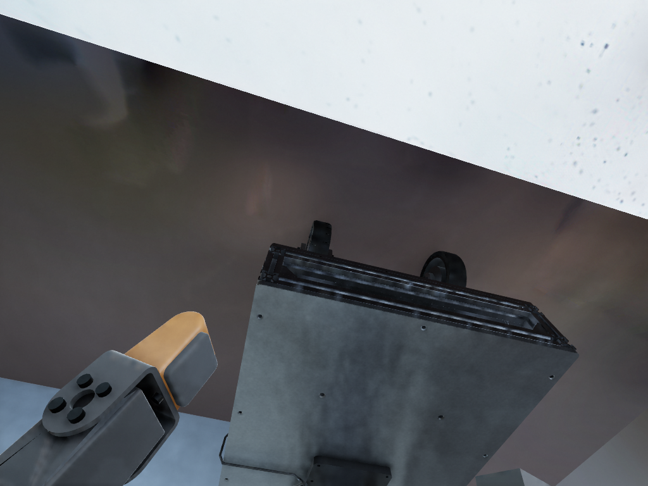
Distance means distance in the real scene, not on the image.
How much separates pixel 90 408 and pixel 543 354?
0.607 m

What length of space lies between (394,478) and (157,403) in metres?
0.756

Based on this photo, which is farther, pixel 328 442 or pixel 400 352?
pixel 328 442

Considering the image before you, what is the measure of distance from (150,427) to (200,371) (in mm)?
23

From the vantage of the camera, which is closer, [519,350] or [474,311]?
[519,350]

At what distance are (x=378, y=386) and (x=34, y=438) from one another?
52.8 centimetres

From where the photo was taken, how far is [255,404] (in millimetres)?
568

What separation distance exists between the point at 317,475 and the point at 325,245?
0.485m

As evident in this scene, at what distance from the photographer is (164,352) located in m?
0.113

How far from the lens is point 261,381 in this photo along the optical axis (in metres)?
0.541

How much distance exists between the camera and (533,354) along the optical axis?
0.501 m

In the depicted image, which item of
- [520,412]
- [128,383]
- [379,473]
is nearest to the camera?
[128,383]

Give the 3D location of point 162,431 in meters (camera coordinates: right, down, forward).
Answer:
(-0.059, 0.068, 0.112)

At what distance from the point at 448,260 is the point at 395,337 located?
339 mm

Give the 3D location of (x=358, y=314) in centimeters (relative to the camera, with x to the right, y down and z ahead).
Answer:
(5.3, 11.0, 47.0)

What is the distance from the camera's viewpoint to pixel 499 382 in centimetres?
53.2

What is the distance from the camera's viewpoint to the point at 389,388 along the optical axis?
543mm

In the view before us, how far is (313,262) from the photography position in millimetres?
541

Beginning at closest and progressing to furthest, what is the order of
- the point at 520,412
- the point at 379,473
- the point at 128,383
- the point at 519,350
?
the point at 128,383, the point at 519,350, the point at 520,412, the point at 379,473

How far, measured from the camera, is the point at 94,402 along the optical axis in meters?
0.091

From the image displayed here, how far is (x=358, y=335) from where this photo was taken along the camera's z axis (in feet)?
1.605

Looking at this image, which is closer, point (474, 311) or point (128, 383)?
point (128, 383)

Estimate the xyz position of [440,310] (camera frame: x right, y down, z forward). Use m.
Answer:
(0.193, 0.112, 0.509)
